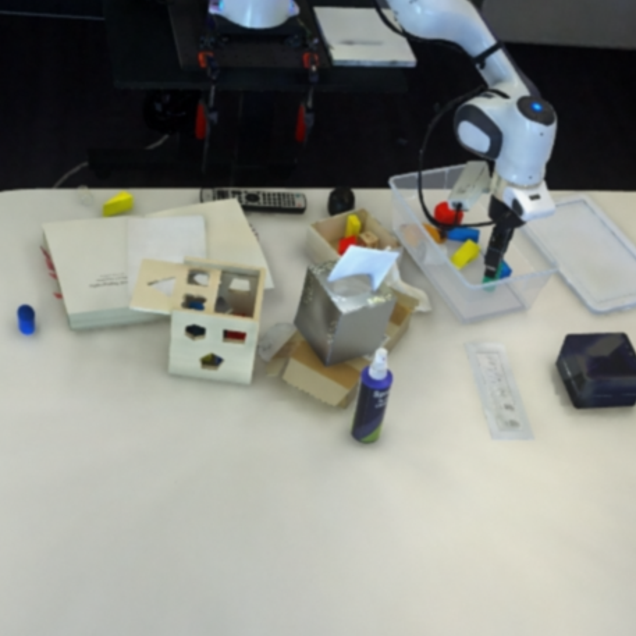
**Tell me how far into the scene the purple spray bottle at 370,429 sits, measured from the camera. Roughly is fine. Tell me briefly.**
Close to 6 ft.

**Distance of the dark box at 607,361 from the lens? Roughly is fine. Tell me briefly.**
Depth: 7 ft.

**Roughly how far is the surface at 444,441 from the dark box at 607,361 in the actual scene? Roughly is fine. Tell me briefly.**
Roughly 1 ft in a straight line.

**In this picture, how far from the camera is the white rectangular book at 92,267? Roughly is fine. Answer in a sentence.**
That's 7 ft.

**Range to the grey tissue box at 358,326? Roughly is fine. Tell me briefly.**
Maybe 7 ft.

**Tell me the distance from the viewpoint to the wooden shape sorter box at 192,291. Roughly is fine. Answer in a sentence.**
It's 7 ft away.

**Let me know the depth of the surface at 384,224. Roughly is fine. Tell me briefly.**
8 ft from the camera.

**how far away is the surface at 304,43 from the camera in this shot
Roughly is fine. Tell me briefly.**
Looks like 8 ft.

